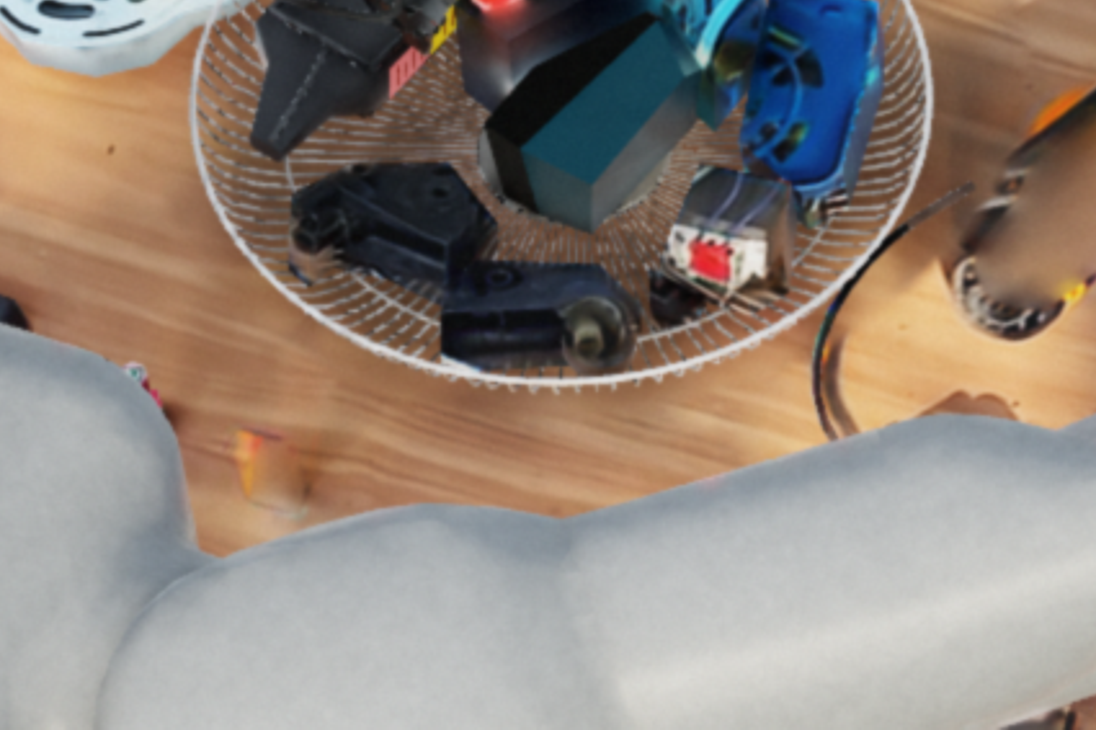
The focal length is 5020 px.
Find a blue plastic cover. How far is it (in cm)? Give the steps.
Pixel: (805, 130)
Endpoints: (748, 93), (873, 120)
Size in pixels = sqrt((873 - 748)^2 + (120 - 93)^2) = 128 px
Physical size: about 6.1 cm
Depth = focal length * physical size / size in pixels = 5020 * 6.1 / 128 = 239.2 cm
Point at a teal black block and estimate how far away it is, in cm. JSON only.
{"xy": [571, 138], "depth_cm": 232.7}
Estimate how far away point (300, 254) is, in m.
2.342
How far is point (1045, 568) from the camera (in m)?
1.388
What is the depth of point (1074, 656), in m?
1.401
